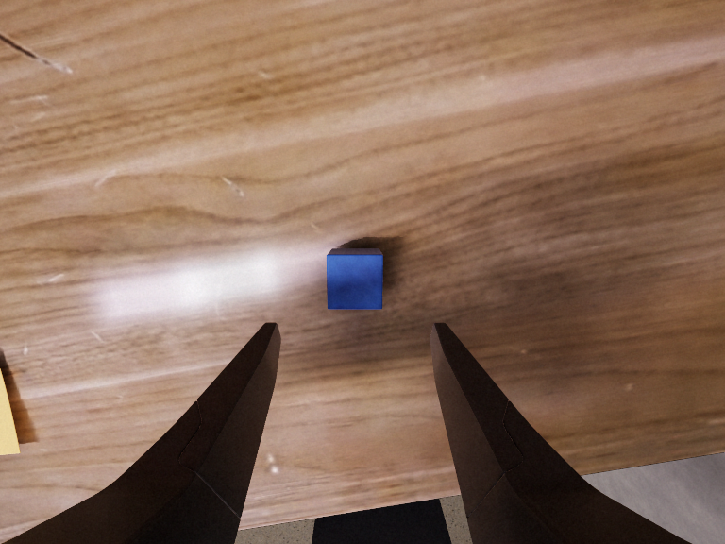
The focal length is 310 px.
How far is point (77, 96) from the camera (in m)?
0.148
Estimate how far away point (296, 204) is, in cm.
15.8
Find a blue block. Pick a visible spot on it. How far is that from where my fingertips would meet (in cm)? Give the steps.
Where the fingertips would meet: pixel (355, 331), depth ≈ 11.5 cm
Blue block: pixel (351, 291), depth ≈ 14.0 cm
Forward = object depth − fingertip depth = 14.0 − 11.5 = 2.5 cm
Right of the fingertips ≈ -0.2 cm
Down from the fingertips ≈ -1.3 cm
Distance = √(forward² + right² + down²) = √(2.5² + (-0.2)² + (-1.3)²) = 2.8 cm
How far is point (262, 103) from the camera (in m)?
0.149
